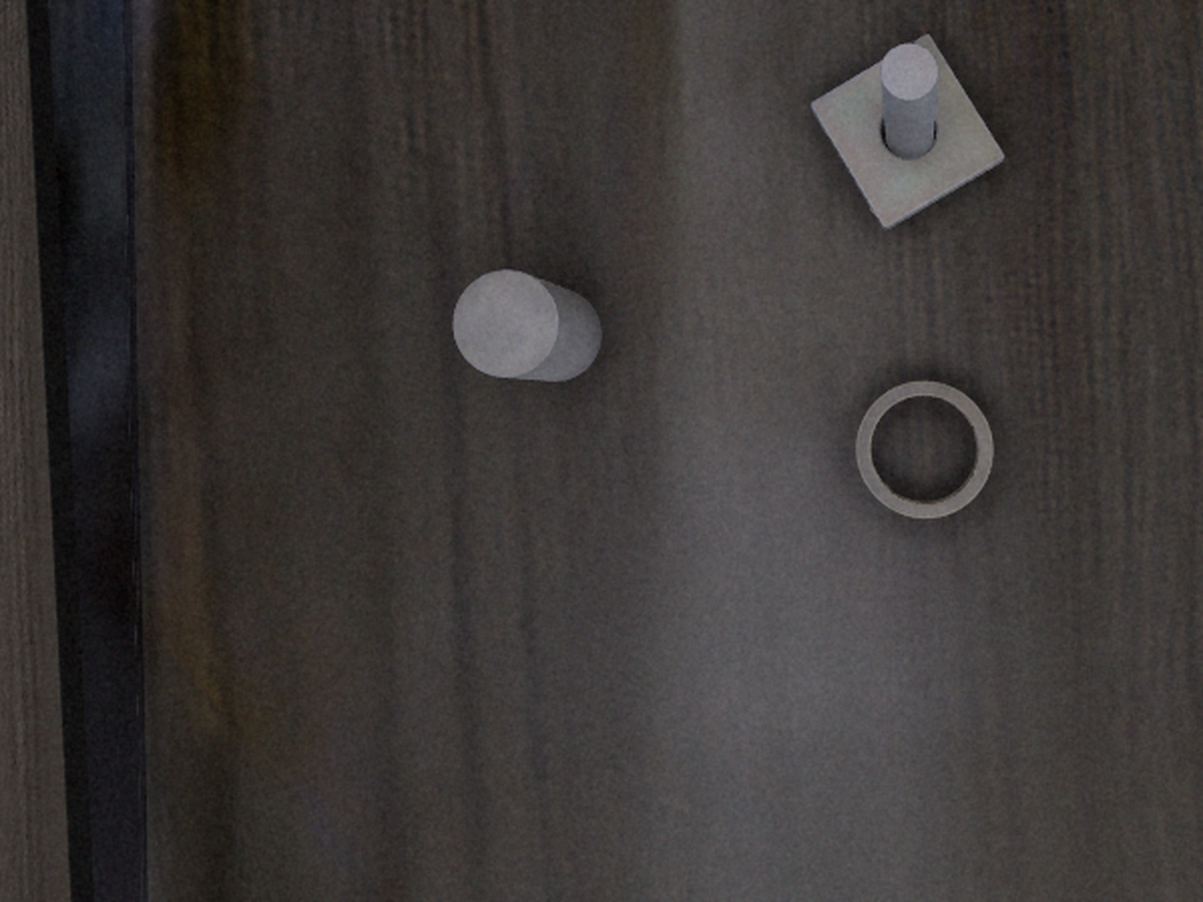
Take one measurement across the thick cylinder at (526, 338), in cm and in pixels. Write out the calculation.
Actual span: about 2.8 cm
Opposite edges: (523, 379), (532, 275)
Apparent span = sqrt((532 - 523)^2 + (379 - 275)^2) = 104 px
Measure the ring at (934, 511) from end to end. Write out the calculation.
Actual span: about 4.1 cm
Opposite edges: (855, 449), (994, 449)
Apparent span = 994 - 855 = 139 px
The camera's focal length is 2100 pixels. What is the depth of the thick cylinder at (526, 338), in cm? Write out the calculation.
Depth = focal length * actual span / apparent span = 2100 * 2.8 / 104 = 56.5 cm
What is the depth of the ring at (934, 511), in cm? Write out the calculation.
Depth = focal length * actual span / apparent span = 2100 * 4.1 / 139 = 61.9 cm
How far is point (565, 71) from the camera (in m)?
0.666
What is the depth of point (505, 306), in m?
0.569
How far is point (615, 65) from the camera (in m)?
0.665
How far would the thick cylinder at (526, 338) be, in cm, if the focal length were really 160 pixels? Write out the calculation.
Depth = focal length * actual span / apparent span = 160 * 2.8 / 104 = 4.3 cm
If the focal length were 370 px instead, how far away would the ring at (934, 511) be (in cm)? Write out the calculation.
Depth = focal length * actual span / apparent span = 370 * 4.1 / 139 = 10.9 cm
